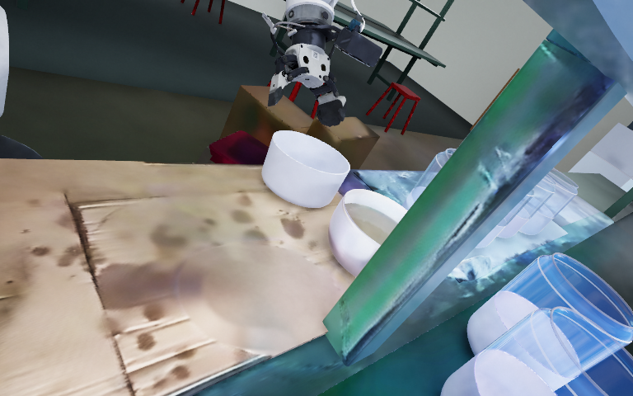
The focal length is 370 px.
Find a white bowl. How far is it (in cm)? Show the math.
Position in the image: (304, 175)
Endpoints: (267, 152), (338, 188)
Apparent size = √((338 − 267)² + (188 − 152)²) = 80 px
Real size ≈ 14.7 cm
Depth = focal length × real size ÷ apparent size = 370 × 14.7 ÷ 80 = 68.0 cm
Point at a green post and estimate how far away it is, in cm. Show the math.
Position in the image: (467, 195)
Endpoints: (328, 330), (588, 63)
Apparent size = √((588 − 328)² + (330 − 63)²) = 373 px
Real size ≈ 38.0 cm
Depth = focal length × real size ÷ apparent size = 370 × 38.0 ÷ 373 = 37.7 cm
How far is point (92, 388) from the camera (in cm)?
31.3
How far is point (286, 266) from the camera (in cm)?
54.0
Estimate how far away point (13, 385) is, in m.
0.291
